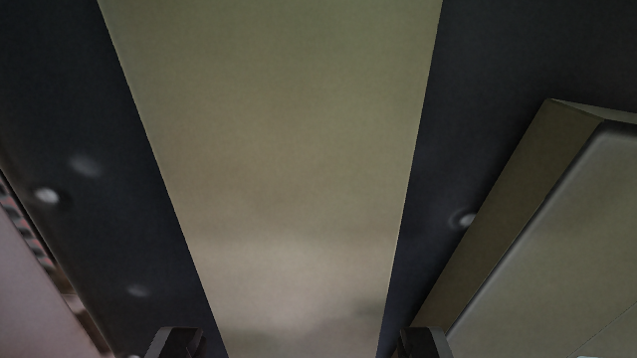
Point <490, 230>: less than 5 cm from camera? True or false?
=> false
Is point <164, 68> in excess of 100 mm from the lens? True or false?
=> false
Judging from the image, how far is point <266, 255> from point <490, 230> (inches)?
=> 3.3
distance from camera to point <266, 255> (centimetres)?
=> 9.4
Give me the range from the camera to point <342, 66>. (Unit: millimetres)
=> 62
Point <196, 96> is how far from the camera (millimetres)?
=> 65
